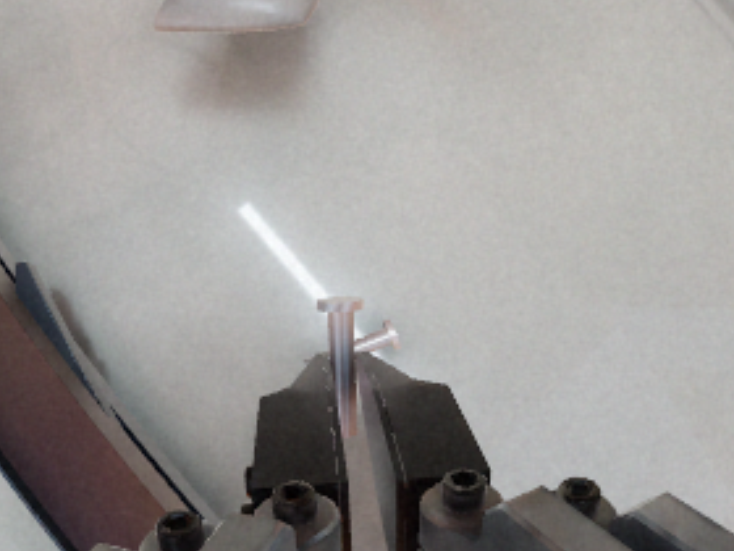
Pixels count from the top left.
Query: Which of point (30, 318) and point (593, 347) is at the front, depth-wise?
Result: point (30, 318)
Query: Does the camera see point (326, 38) at a greater distance than point (1, 368)?
Result: yes
Query: Point (572, 17) is it farther from camera than point (410, 384)?
Result: yes
Query: How far does point (701, 352) lie from the point of view of this shot?
Result: 21.3 centimeters
Query: Point (593, 347) to point (326, 38), how far?
Result: 14.4 centimeters
Query: Estimate the true distance between point (572, 17) and point (30, 318).
Result: 22.4 centimeters
